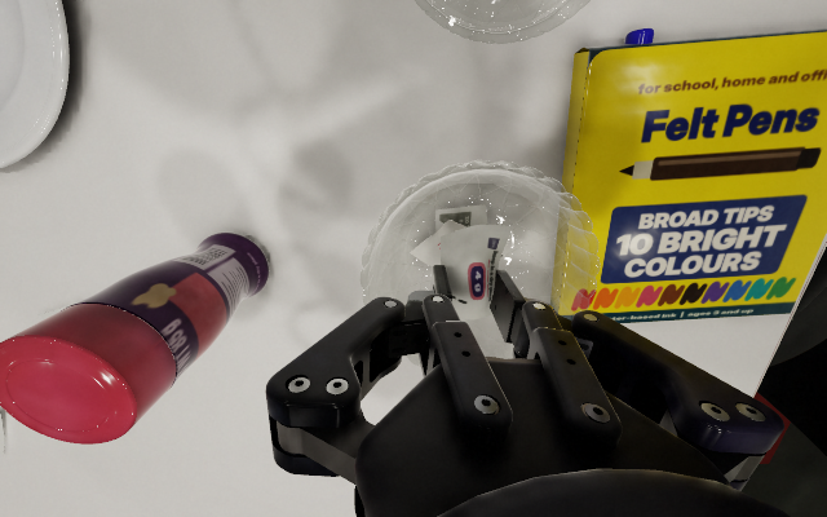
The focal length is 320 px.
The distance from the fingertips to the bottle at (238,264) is 137 millimeters.
